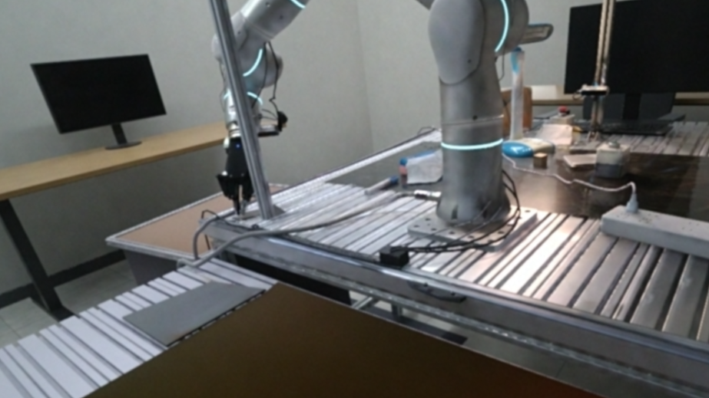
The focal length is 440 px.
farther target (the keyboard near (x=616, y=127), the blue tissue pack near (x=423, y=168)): The keyboard
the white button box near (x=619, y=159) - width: 0.09 m
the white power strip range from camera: 0.82 m
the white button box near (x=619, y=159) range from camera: 1.16 m
